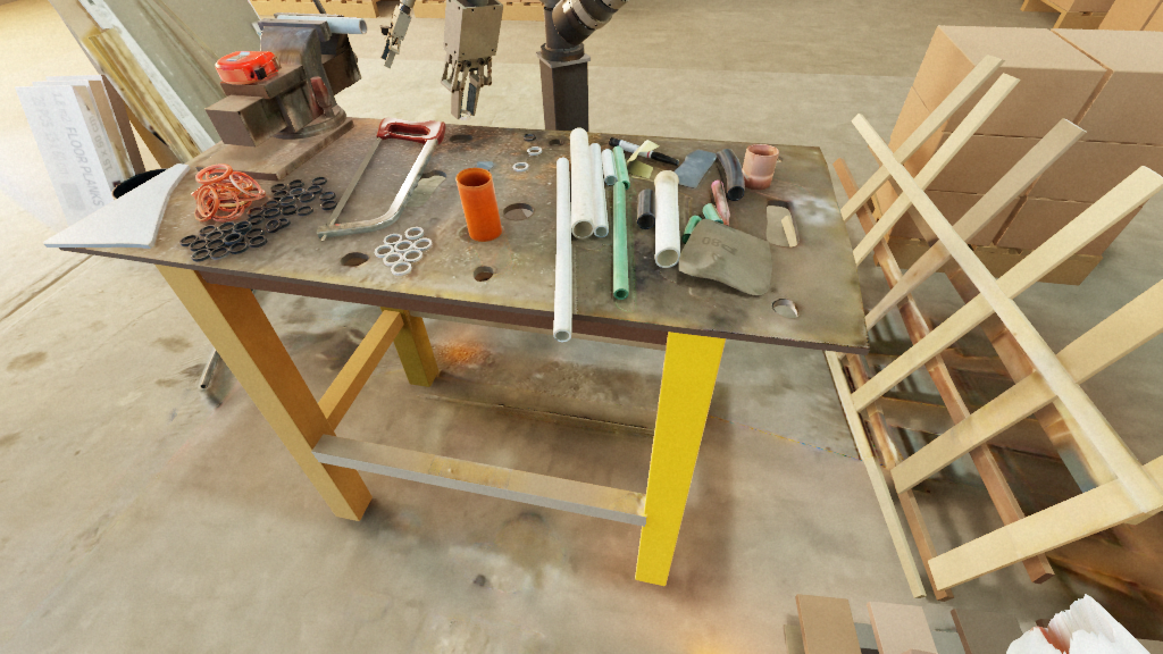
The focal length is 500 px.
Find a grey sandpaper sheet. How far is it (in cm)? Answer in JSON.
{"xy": [738, 252], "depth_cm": 67.4}
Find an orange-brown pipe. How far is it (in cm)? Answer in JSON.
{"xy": [753, 172], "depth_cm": 79.7}
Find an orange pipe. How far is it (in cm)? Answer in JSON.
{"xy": [480, 220], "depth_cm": 70.8}
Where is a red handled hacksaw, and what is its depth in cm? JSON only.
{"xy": [365, 226], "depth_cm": 75.2}
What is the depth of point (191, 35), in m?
1.76
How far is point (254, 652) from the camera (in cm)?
107.5
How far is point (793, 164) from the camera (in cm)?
87.4
